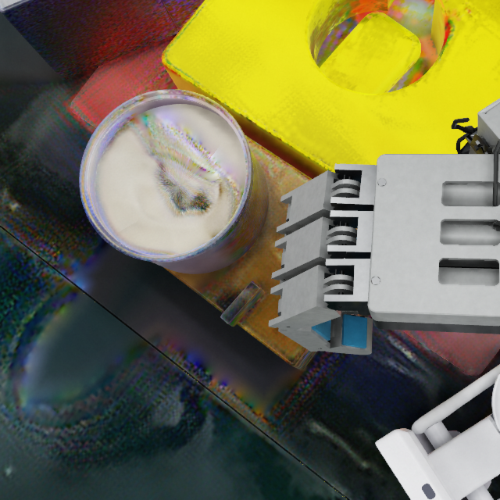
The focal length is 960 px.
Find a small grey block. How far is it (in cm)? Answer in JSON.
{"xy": [241, 303], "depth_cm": 75.5}
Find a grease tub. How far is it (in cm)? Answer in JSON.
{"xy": [154, 151], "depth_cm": 75.0}
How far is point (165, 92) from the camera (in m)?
0.71
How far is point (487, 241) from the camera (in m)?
0.56
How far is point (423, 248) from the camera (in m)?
0.56
